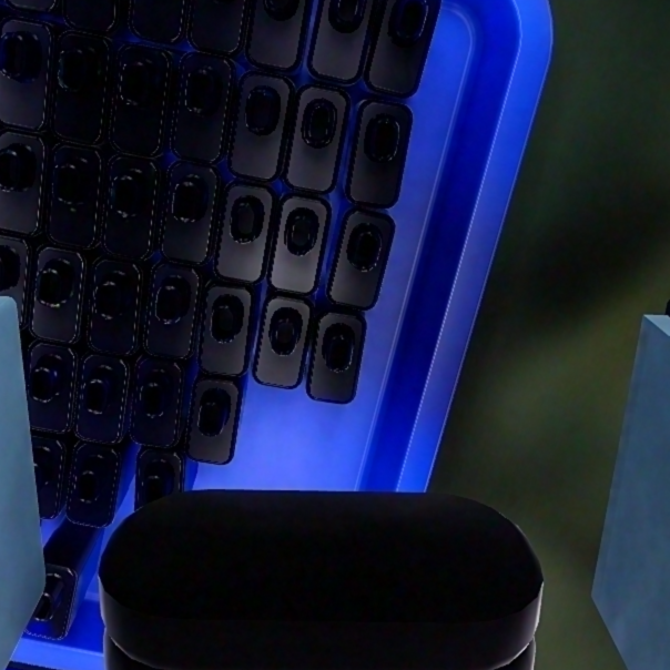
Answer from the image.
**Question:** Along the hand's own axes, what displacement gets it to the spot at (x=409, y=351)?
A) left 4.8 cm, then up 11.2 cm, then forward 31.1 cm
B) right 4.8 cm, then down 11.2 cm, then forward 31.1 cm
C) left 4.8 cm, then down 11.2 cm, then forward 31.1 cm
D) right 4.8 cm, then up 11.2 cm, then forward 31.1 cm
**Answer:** B

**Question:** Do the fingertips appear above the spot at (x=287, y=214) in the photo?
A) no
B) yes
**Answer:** A

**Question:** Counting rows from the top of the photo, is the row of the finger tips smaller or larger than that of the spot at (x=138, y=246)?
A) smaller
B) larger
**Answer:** B

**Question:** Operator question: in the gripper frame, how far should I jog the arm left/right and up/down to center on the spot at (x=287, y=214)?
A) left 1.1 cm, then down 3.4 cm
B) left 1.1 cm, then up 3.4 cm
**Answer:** A

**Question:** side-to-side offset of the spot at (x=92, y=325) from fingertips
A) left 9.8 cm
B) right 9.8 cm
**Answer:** A

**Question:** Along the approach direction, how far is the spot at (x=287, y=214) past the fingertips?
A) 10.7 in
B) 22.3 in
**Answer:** A

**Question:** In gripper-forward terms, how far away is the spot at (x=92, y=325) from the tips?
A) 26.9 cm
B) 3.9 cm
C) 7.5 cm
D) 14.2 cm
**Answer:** A

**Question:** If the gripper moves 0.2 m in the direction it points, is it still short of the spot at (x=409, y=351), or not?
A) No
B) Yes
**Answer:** B

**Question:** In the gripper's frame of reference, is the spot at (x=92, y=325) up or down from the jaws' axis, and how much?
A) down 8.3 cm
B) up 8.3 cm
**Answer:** A

